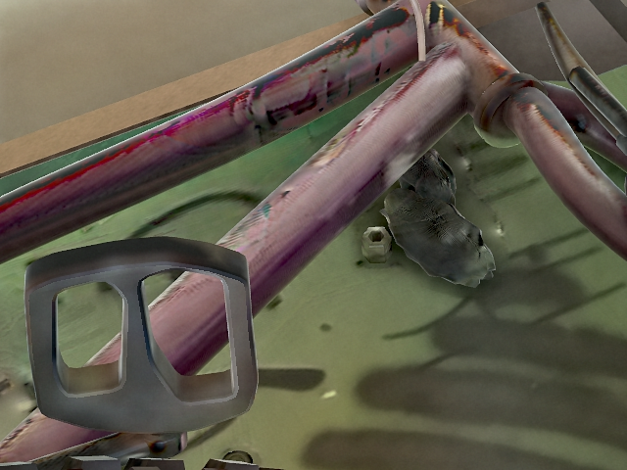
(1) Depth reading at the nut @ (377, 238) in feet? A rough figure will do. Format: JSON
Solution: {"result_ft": 5}
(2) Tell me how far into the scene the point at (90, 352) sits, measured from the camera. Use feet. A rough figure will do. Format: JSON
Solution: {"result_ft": 5}
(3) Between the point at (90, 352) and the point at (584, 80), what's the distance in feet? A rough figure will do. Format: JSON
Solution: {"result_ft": 1}
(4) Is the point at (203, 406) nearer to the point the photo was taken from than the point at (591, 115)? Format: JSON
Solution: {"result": true}
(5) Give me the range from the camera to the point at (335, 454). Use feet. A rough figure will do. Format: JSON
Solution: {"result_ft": 4}
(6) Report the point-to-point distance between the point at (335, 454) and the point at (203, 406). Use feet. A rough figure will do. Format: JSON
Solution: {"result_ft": 1}
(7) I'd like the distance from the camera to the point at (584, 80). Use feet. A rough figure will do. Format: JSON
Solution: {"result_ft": 4}
